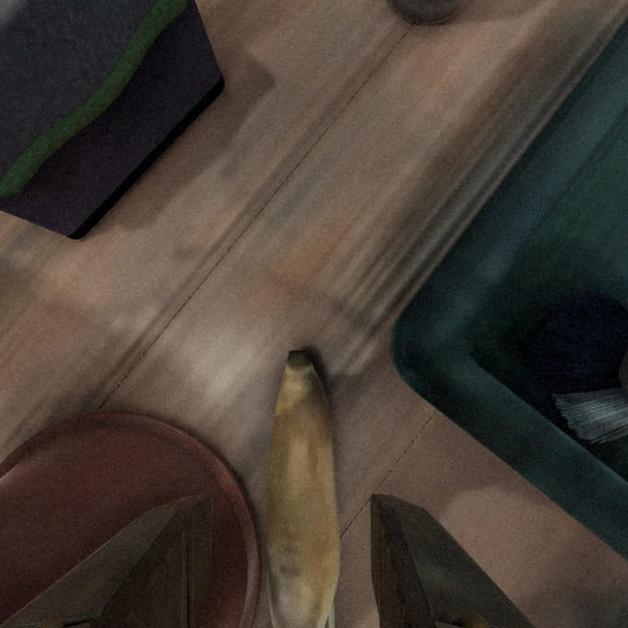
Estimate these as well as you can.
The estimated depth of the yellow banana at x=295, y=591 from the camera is 0.097 m.
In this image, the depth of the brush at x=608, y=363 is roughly 0.104 m.
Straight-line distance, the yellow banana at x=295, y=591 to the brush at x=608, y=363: 0.166 m.
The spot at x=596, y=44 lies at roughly 0.153 m from the camera.
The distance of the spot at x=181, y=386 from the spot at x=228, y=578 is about 0.095 m.
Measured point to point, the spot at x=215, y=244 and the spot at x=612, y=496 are 0.182 m apart.
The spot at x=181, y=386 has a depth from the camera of 0.136 m.
